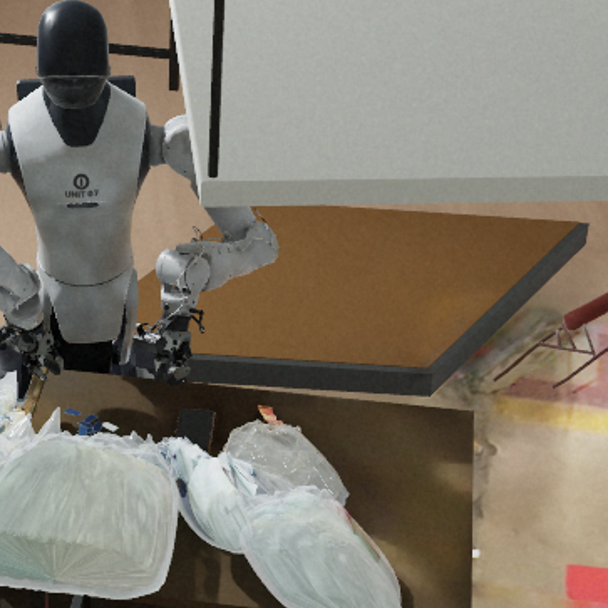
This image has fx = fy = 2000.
how far between the spot at (411, 448) and the large translucent bag seen at (87, 486)
(in m) -> Around 0.83 m, point to point.
distance camera the spot at (381, 496)
(in m) -> Roughly 4.43 m.
Say the depth of the pale bag seen at (290, 538). (in m) -> Estimated at 4.11 m.
